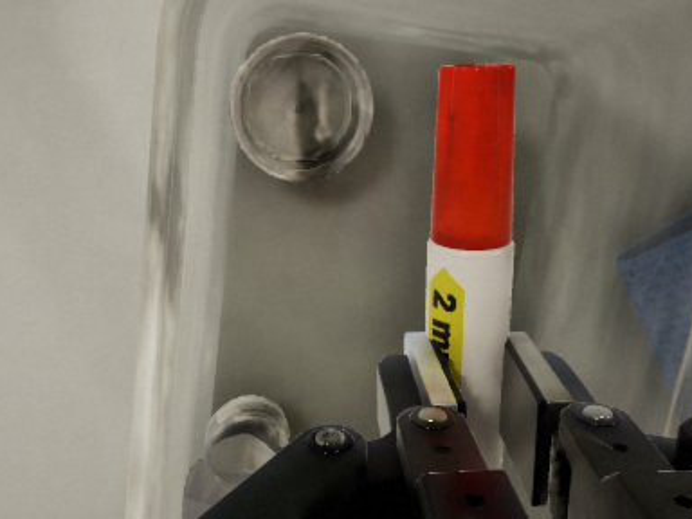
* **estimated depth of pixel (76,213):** 16.1 cm.
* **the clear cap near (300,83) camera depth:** 16.2 cm.
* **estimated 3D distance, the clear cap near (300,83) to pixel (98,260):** 6.2 cm.
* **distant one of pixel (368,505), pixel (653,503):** Pixel (368,505).
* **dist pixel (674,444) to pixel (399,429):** 4.7 cm.
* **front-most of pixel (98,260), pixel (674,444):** Pixel (674,444).
